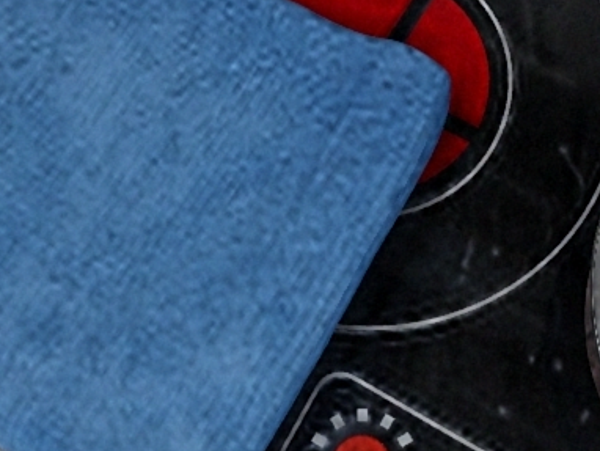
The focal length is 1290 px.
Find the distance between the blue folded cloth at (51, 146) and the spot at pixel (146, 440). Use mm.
Approx. 63 mm
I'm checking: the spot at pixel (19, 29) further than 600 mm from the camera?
No
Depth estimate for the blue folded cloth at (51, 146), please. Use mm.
Approx. 262 mm
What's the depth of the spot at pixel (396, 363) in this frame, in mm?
Approx. 255 mm
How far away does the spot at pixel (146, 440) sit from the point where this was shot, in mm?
Approx. 244 mm
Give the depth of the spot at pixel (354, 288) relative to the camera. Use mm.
Approx. 253 mm
